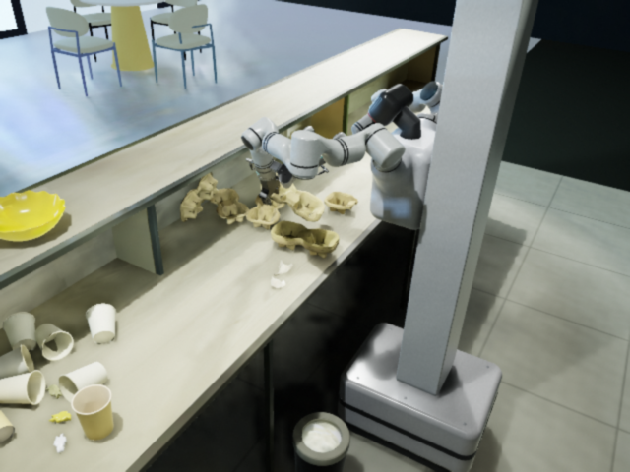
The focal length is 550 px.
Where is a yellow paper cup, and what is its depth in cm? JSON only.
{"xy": [94, 403], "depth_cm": 119.5}
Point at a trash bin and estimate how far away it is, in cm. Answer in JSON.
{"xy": [315, 431], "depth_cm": 181.6}
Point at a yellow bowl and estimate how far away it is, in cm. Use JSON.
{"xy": [31, 207], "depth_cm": 136.2}
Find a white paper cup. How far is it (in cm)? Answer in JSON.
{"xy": [18, 325], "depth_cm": 136.8}
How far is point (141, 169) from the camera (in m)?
1.60
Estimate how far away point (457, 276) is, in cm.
166.4
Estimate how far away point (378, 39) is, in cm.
311.7
